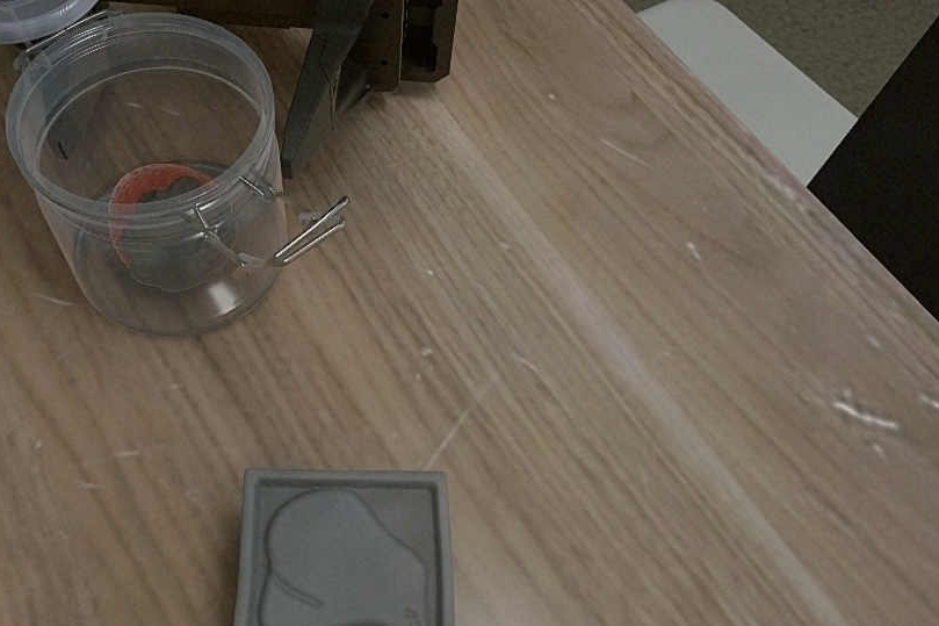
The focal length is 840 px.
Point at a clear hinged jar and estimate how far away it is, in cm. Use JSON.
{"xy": [212, 267], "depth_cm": 27.0}
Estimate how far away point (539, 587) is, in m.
0.264
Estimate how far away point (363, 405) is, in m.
0.292
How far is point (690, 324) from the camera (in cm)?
31.0
